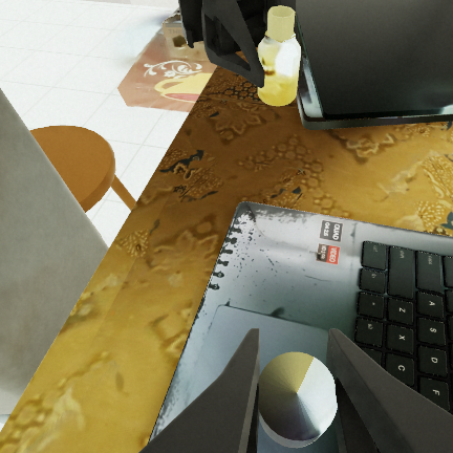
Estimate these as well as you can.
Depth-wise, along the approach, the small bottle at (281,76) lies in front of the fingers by one hundred ninety-six millimetres.
